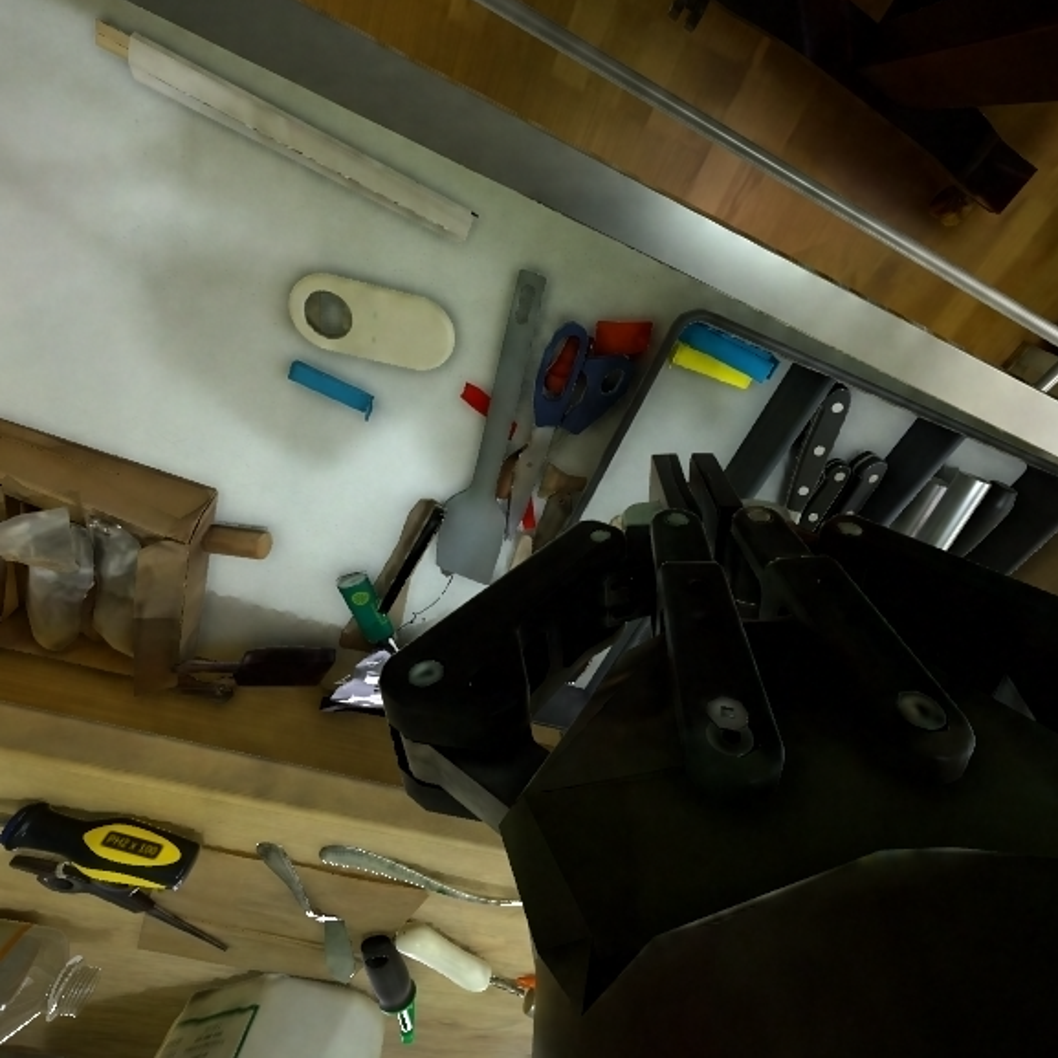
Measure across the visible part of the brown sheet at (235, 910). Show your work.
Physical size ≈ 12.0 cm
Edge pixels: (150, 894), (324, 927)
Apparent size = √((324 − 150)² + (927 − 894)²) = 177 px
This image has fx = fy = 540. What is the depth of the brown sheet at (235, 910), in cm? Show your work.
Depth = focal length × physical size / apparent size = 540 × 12.0 / 177 = 36.6 cm
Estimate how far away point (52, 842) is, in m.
0.30
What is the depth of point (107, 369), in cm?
37.4
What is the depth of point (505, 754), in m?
0.08
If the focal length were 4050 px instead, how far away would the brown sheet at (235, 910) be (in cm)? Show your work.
Depth = focal length × physical size / apparent size = 4050 × 12.0 / 177 = 274.6 cm
